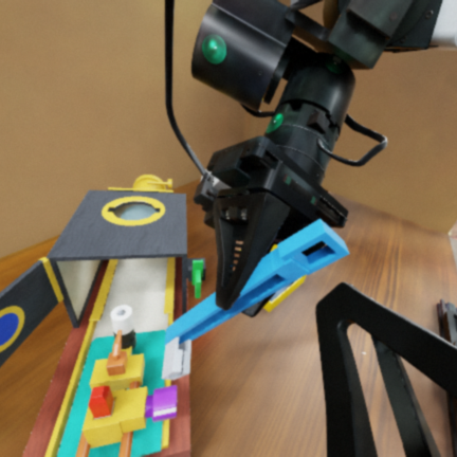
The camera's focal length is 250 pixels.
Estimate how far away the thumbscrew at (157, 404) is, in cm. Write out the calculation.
Real span ≈ 2.7 cm
Opposite edges: (145, 404), (176, 404)
Span in the image = 176 − 145 = 31 px
Distance = focal length × real span ÷ span in the image = 250 × 2.7 ÷ 31 = 21.8 cm
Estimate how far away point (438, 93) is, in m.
0.708
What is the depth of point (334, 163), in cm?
91.9
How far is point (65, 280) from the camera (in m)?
0.284
